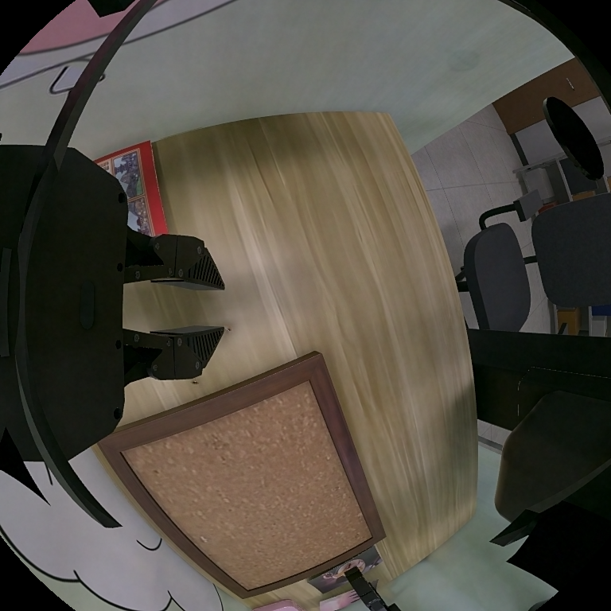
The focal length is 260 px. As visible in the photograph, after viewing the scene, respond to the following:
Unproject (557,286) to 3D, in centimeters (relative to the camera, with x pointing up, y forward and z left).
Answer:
(8.7, 78.9, -111.9)

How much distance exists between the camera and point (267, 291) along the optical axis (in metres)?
0.295

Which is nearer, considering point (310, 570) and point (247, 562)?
point (247, 562)

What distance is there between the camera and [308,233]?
311mm

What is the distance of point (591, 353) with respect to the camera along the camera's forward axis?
0.843 feet

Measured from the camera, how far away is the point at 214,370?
27.5 centimetres

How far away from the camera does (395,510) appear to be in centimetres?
36.1

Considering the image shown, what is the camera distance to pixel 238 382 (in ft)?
0.929

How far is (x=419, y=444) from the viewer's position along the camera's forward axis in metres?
0.371

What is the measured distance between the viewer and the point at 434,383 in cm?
37.8

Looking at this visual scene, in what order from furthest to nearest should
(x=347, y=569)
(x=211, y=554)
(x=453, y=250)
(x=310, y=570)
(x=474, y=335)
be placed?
(x=453, y=250) > (x=474, y=335) > (x=347, y=569) > (x=310, y=570) > (x=211, y=554)

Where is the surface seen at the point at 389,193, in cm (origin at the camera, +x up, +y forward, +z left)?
(16.5, 35.2, -12.4)

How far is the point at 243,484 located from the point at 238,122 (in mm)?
461

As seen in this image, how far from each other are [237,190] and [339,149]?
0.528 ft

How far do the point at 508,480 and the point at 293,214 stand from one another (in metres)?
0.439

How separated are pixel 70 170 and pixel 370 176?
0.371 m

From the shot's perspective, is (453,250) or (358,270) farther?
(453,250)

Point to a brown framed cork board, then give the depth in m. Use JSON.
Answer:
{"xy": [249, 495], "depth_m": 0.267}
